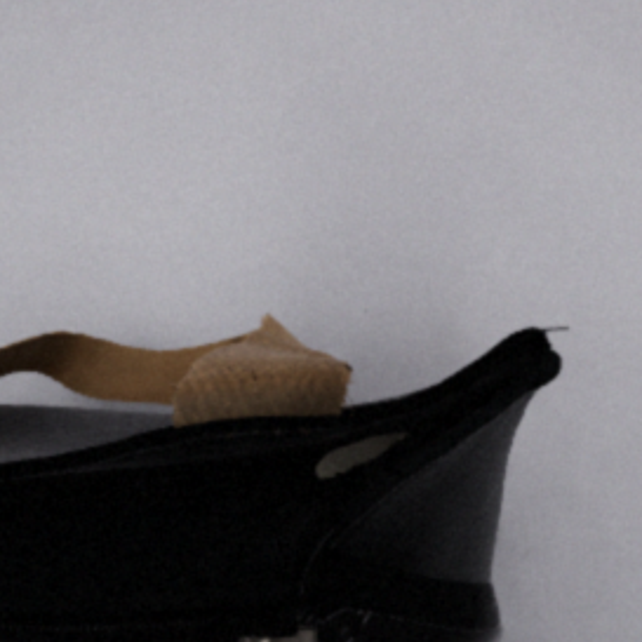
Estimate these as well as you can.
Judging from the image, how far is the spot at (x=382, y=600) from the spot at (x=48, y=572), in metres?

0.052 m

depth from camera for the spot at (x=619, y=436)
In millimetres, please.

295 mm

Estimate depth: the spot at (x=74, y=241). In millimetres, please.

345 mm

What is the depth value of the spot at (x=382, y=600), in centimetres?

10.6 cm

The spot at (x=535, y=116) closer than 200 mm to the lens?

no

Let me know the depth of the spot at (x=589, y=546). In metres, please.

0.275 m

